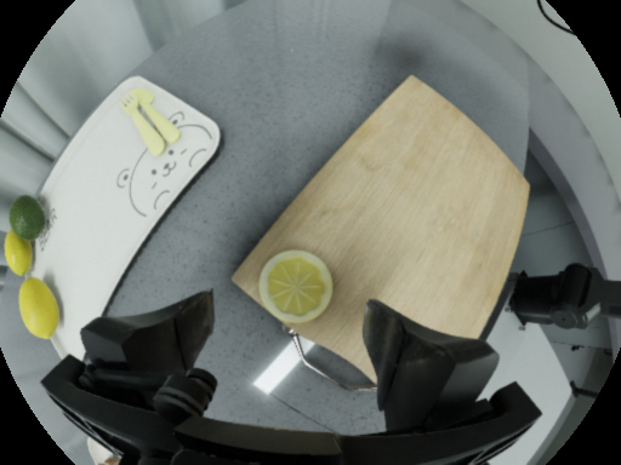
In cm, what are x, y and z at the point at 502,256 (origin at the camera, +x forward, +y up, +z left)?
(19.1, -2.7, -21.6)

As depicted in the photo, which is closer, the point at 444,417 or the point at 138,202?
the point at 444,417

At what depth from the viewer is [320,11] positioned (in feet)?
0.92

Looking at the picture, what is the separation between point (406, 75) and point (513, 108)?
0.853 ft

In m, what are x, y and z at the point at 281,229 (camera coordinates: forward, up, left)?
(0.183, 0.002, 0.023)

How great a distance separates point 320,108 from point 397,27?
0.30 metres

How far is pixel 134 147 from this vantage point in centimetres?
20.4

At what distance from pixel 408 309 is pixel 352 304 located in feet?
0.17

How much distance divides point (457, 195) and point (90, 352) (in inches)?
11.09

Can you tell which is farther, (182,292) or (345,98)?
(345,98)

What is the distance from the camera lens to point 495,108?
26.0 centimetres

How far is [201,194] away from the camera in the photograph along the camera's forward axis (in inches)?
7.95

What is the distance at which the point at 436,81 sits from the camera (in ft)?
0.84

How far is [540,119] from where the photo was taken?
0.921ft

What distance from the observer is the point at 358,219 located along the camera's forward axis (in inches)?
7.39

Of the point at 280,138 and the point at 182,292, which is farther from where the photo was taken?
the point at 280,138

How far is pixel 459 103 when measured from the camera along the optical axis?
0.25 m
